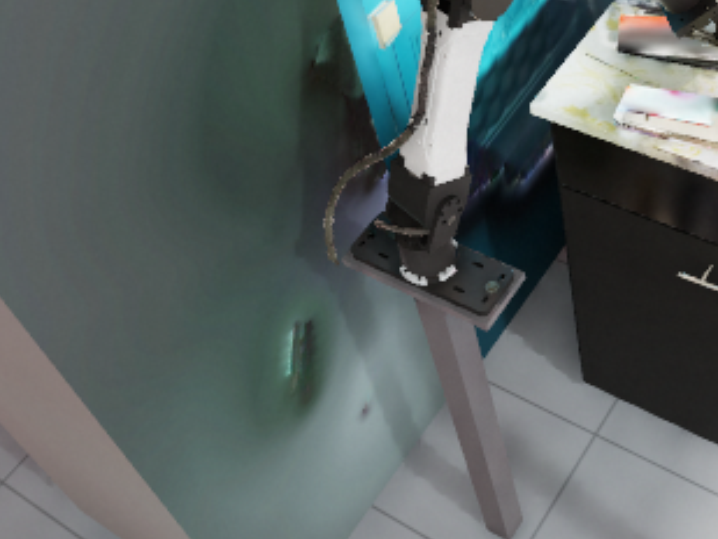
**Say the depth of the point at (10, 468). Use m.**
2.16

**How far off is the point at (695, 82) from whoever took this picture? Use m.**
1.38

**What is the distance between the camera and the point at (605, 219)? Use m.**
1.52

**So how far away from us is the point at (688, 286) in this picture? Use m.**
1.52

